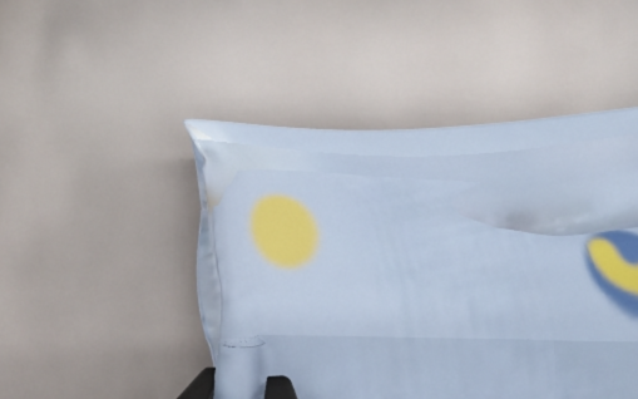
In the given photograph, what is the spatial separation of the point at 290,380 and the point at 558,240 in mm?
60

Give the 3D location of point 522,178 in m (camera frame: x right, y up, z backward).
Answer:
(0.042, 0.004, -0.095)

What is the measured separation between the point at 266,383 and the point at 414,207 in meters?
0.043

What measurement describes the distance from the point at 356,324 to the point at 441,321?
0.054 feet

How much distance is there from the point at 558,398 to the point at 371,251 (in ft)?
0.144

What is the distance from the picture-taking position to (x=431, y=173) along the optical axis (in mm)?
96

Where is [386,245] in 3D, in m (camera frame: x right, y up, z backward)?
(0.013, -0.009, -0.087)

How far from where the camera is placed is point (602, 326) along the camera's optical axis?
8.8 centimetres

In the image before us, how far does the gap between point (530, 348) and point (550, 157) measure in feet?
0.128

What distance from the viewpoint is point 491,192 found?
3.68 inches

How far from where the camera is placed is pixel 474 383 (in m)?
0.085

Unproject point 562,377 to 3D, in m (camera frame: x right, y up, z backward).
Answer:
(0.045, -0.033, -0.086)

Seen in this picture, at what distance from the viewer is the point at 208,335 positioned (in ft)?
0.312

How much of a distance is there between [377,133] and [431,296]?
3.7 centimetres

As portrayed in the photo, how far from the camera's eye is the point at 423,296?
0.280 ft

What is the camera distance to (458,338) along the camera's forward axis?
0.084m

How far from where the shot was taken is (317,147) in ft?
0.318

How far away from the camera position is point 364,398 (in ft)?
0.263
